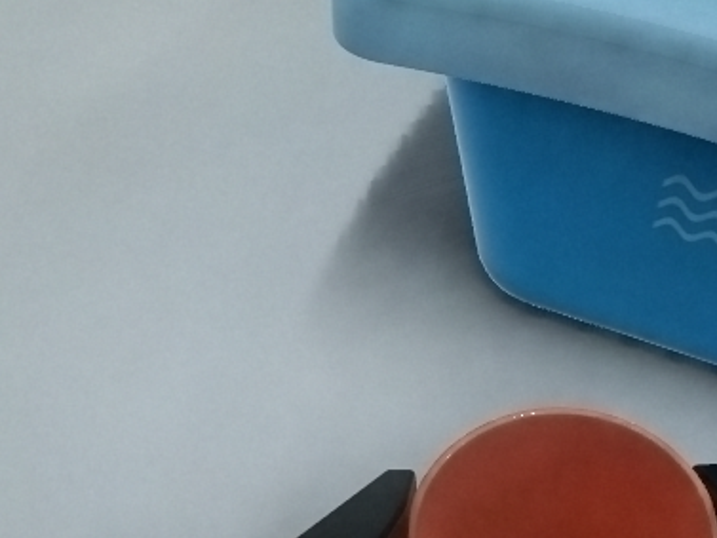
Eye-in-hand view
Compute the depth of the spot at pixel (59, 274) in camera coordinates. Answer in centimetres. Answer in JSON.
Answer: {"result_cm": 22.3}
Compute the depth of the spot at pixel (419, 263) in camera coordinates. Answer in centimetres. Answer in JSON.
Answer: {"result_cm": 20.6}
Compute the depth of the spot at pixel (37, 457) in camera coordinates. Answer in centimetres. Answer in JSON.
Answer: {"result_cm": 17.8}
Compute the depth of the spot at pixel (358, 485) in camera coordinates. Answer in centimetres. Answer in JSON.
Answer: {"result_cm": 16.2}
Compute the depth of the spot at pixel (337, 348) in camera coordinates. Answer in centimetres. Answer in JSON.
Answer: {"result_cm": 18.9}
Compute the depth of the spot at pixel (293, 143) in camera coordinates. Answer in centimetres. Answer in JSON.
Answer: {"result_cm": 25.1}
